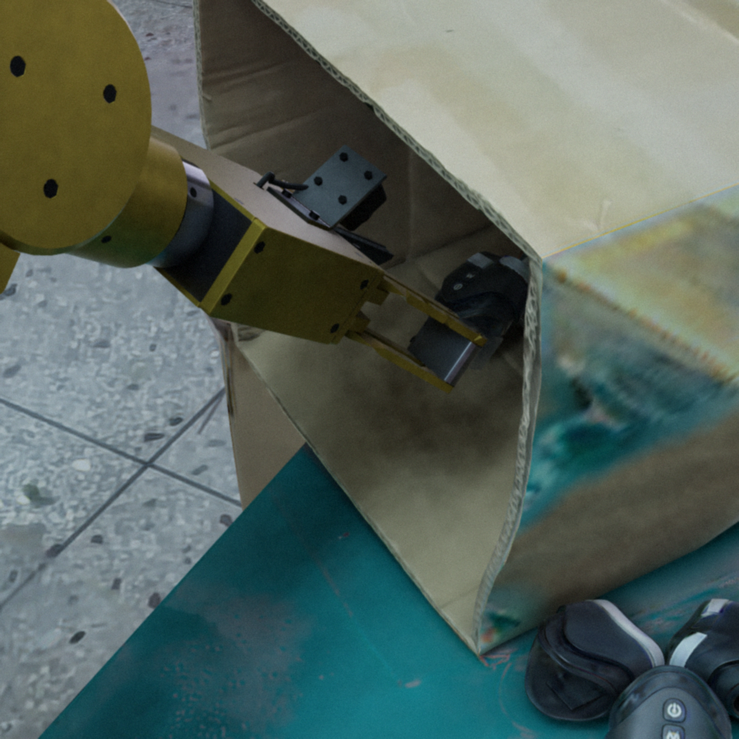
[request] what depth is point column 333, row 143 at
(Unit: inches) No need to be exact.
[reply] 25
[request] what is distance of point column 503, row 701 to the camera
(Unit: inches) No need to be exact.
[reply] 21
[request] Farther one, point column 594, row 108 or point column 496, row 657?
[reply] point column 496, row 657
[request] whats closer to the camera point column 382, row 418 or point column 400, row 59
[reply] point column 400, row 59
